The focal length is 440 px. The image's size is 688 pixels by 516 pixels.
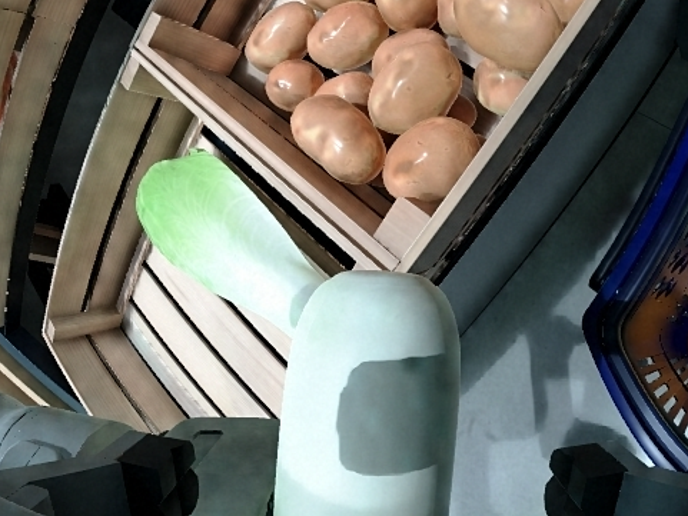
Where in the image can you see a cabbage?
(342,379)

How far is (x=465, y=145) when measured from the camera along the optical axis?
0.872ft

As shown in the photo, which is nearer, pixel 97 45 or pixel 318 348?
pixel 318 348

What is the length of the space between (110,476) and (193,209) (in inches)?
15.02

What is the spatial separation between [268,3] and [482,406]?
0.72 meters

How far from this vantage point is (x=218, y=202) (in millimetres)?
414

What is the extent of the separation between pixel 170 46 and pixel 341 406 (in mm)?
415

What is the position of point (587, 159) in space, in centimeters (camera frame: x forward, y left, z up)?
(55.7, -35.1, 14.3)

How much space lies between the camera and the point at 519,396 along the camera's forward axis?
684mm

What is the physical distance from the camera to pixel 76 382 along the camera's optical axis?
1.722ft

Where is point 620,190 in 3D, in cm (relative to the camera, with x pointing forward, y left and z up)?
(60.7, -44.5, 10.8)

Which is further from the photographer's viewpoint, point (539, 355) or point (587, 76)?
point (539, 355)

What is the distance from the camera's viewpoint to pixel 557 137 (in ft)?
1.32

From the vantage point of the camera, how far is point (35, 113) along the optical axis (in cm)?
37.3

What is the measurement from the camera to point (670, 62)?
547 millimetres

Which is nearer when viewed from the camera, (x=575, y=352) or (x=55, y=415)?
(x=55, y=415)

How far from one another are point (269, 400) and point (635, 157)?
0.66 m

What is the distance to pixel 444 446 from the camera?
13.9 centimetres
